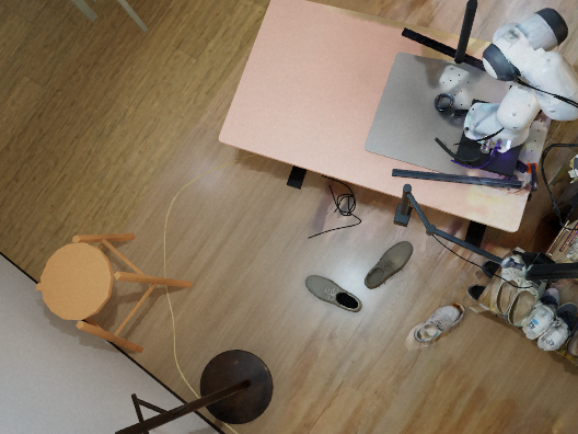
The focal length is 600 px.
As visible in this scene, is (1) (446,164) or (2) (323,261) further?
(2) (323,261)

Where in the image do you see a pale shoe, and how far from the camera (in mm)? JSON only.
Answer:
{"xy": [526, 295], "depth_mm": 2430}

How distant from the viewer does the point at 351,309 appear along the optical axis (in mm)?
2909

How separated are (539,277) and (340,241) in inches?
56.94

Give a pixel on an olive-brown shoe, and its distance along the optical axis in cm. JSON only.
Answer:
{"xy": [400, 258], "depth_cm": 294.2}

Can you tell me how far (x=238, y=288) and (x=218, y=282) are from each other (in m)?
0.11

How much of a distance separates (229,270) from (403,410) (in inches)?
43.42

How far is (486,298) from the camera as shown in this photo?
2469mm

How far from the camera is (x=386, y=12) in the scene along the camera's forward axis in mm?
3258

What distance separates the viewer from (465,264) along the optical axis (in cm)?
294.0

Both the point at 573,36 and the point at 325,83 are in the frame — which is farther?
the point at 573,36

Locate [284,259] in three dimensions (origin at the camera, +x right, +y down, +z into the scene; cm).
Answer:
(-2.6, 21.8, 309.7)

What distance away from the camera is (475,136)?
2.20 meters

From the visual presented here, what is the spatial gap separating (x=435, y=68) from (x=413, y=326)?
1.25 m

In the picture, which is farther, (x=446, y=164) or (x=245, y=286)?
(x=245, y=286)

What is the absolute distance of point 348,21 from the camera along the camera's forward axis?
2445mm

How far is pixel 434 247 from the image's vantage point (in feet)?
9.78

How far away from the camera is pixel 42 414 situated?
198.3 cm

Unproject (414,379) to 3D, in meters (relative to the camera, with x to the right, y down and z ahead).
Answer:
(0.598, 0.777, 2.879)
